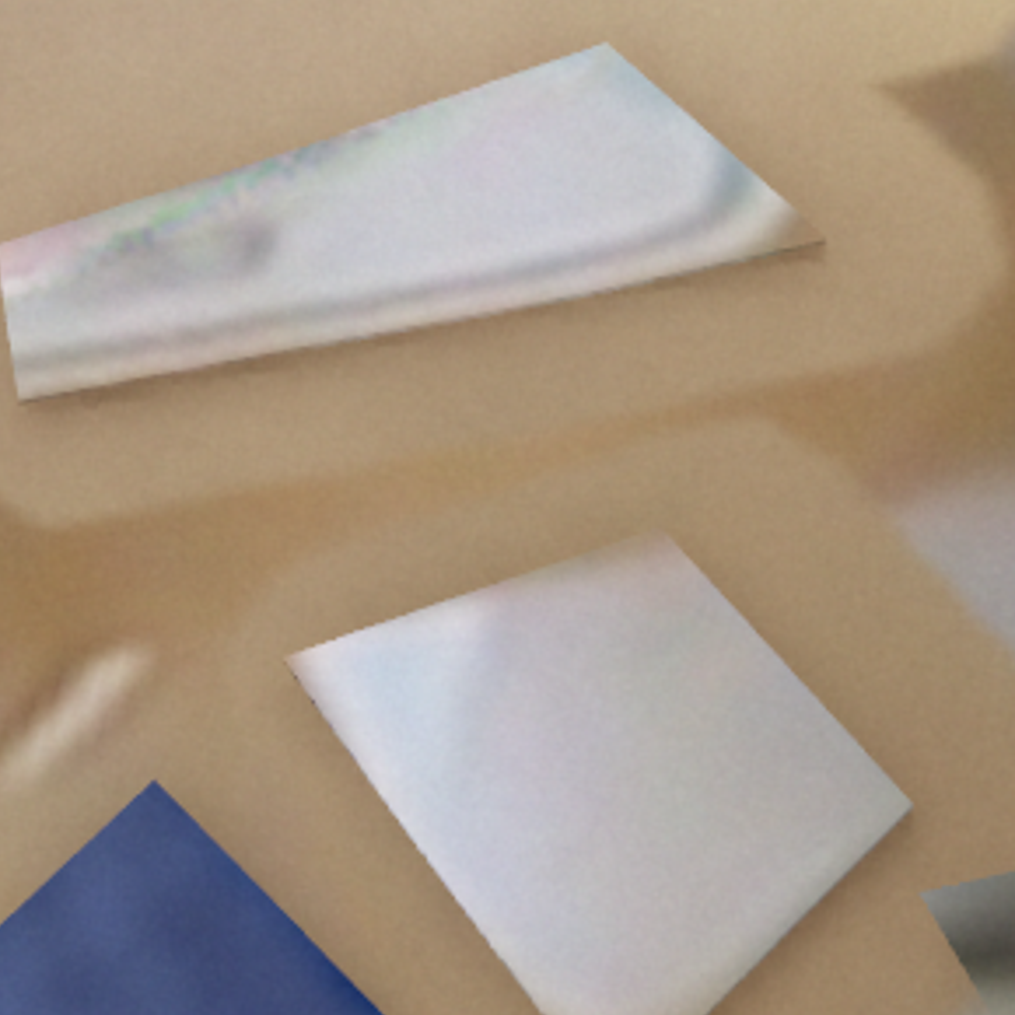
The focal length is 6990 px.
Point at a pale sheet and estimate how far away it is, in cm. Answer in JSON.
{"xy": [229, 250], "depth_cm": 69.5}
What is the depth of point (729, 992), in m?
0.652
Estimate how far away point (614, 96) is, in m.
0.699
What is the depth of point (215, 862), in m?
0.662
